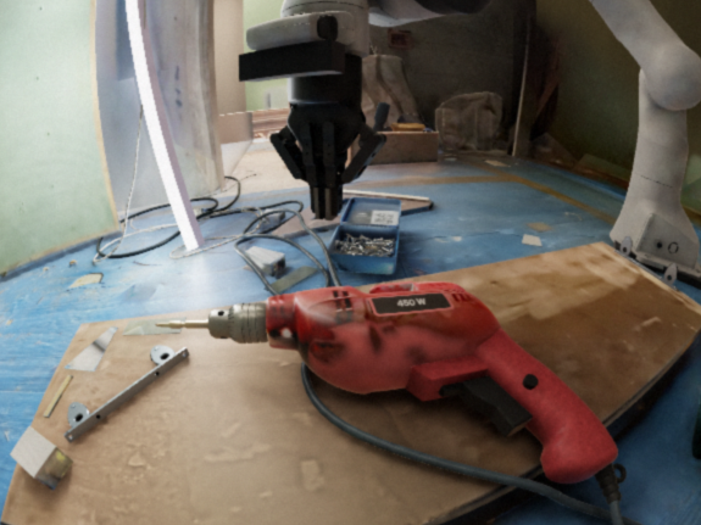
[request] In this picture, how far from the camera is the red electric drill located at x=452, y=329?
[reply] About 196 mm.
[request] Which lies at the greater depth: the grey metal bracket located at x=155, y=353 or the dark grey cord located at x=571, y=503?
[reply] The grey metal bracket.
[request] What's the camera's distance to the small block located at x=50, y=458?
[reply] About 118 mm.
